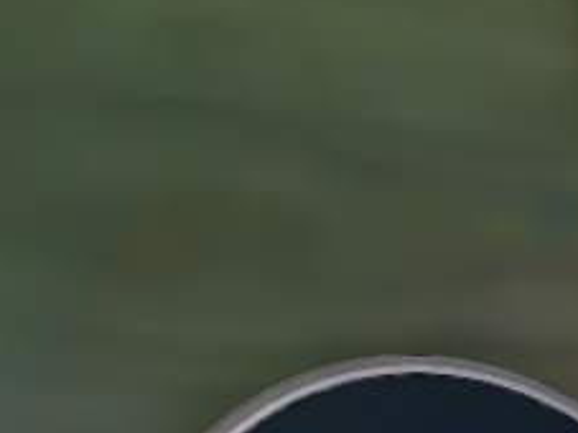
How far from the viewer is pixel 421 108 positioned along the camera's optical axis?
0.234 m

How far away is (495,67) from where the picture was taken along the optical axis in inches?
9.64

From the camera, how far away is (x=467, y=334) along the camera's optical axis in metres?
0.215

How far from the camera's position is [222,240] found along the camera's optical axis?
208 mm

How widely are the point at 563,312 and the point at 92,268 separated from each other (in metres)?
0.080

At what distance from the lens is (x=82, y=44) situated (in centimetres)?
21.6

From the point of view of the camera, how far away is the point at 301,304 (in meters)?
0.207

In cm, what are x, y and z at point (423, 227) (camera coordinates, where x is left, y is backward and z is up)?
(-2.2, -22.2, -0.2)

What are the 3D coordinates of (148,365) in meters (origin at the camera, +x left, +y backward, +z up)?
(0.020, -0.194, -0.021)

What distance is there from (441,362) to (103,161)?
2.38 inches

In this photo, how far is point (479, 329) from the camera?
0.216 m

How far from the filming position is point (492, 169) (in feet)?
0.765

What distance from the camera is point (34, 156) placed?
20.4cm

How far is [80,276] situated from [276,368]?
0.105ft

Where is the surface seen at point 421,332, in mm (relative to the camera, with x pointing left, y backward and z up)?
(-21, -212, -18)
